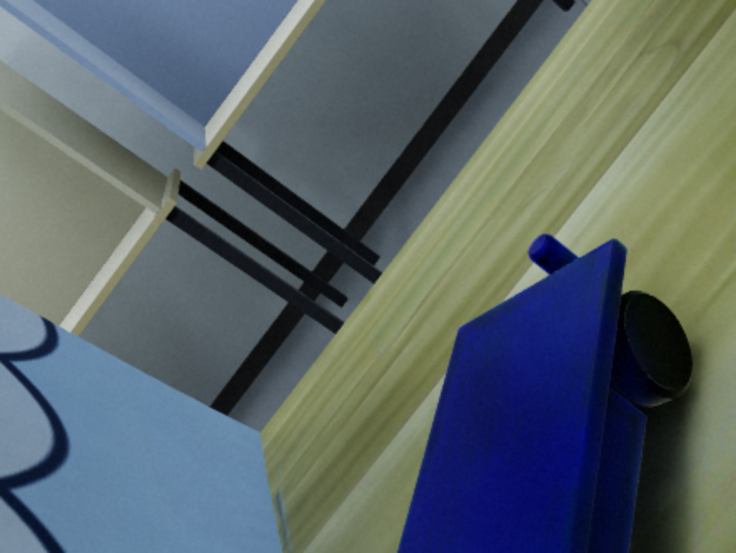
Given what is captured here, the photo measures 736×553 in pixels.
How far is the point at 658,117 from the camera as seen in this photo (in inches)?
14.99

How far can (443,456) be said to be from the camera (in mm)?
267

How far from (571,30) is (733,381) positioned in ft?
1.147

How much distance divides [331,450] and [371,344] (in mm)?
71

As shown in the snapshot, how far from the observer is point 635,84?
0.421 metres

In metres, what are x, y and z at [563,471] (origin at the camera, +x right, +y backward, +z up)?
(0.049, -0.212, -0.049)

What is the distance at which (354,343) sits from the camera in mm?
531

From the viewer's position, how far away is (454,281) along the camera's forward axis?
0.460 metres

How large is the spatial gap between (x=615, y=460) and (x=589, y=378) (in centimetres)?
2.2

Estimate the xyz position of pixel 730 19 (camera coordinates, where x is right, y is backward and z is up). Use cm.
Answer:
(16.0, -38.0, 11.3)

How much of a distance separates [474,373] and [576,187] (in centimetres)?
15.9

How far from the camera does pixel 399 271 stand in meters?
0.541

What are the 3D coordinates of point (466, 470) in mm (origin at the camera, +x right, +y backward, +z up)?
(29, -251, -56)

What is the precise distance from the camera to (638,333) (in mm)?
254

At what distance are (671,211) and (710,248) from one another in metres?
0.037

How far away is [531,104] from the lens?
0.524m

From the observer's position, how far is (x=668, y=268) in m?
0.307
